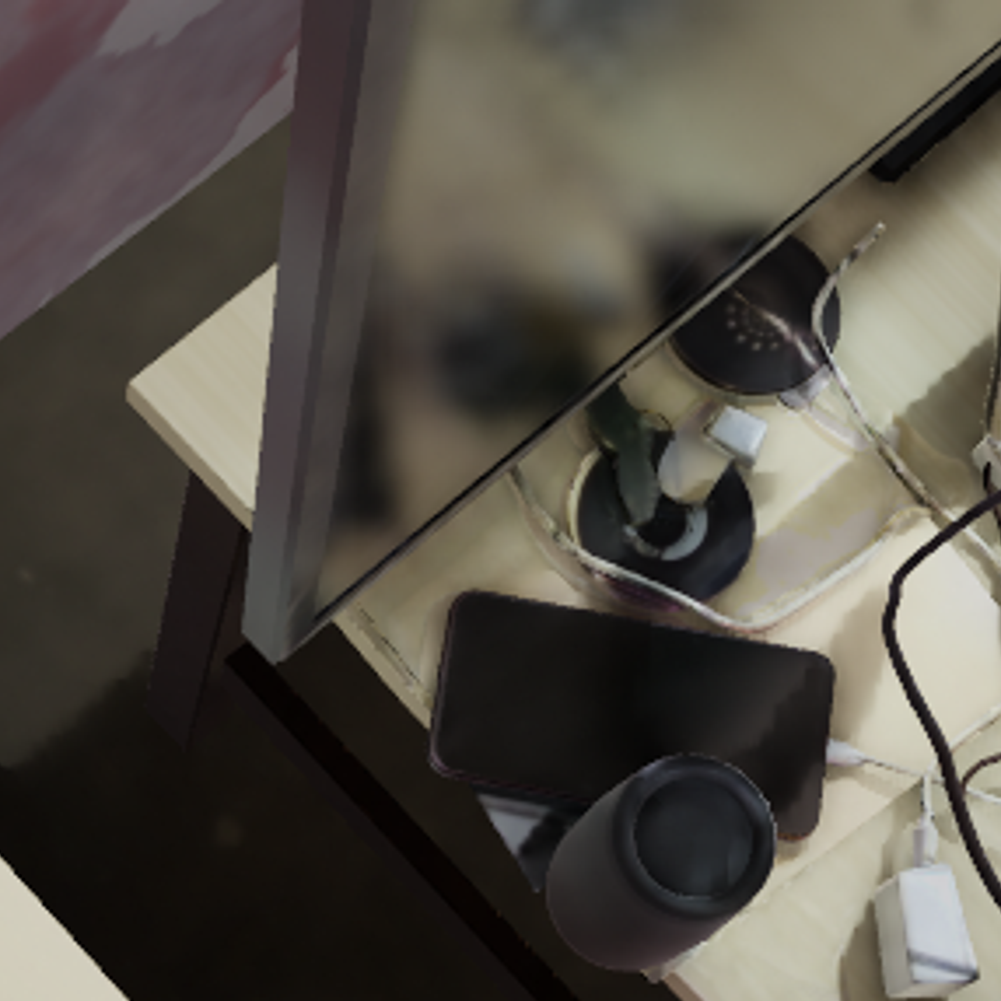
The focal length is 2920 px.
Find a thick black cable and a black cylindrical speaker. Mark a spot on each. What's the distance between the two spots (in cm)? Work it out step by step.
Thick black cable: pixel (960, 820), depth: about 113.8 cm
Black cylindrical speaker: pixel (677, 869), depth: about 105.0 cm
Gap in the image plane: about 11.9 cm
Depth gap = 113.8 - 105.0 = 8.8 cm
Distance = sqrt(gap in the image plane^2 + depth gap^2) = sqrt(11.9^2 + 8.8^2) = 14.8 cm
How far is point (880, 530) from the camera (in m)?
1.283
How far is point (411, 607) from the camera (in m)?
1.243
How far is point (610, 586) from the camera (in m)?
1.253
